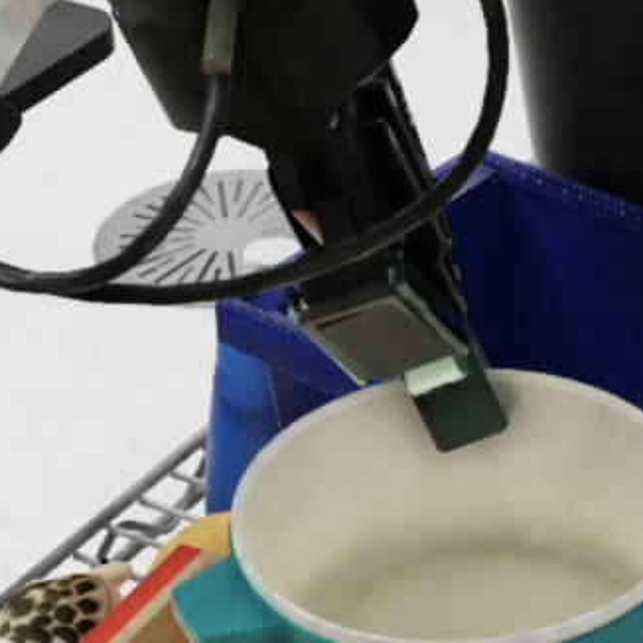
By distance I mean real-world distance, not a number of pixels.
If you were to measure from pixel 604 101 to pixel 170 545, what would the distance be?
8.22 inches

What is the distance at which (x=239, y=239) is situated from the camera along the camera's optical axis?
2825mm

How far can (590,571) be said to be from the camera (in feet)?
3.07

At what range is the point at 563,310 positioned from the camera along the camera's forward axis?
1.15 m

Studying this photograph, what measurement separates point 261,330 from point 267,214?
1.79 metres

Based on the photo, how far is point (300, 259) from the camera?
84.7 centimetres

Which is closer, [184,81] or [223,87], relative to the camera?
[223,87]

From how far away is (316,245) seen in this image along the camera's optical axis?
88.0 cm

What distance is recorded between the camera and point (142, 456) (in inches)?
100.68

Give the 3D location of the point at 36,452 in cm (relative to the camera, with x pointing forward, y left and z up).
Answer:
(257.3, 22.3, -10.2)

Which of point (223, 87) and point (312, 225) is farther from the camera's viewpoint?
point (312, 225)

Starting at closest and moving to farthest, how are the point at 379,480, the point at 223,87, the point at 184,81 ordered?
1. the point at 223,87
2. the point at 184,81
3. the point at 379,480

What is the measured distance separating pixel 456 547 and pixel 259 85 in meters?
0.18

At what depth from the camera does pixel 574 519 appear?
936 mm

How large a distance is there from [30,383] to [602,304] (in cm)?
155.8

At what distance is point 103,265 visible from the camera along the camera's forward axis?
0.77m

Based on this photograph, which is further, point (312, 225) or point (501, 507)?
point (501, 507)

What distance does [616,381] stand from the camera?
3.755 feet

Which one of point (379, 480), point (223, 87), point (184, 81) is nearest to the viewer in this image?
point (223, 87)

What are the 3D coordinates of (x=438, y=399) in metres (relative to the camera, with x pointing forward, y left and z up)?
(0.917, -0.033, -0.022)

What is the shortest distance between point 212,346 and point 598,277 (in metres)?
1.56

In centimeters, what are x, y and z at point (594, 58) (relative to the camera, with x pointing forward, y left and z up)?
(110.3, -9.1, 8.8)

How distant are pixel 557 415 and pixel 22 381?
5.797 feet
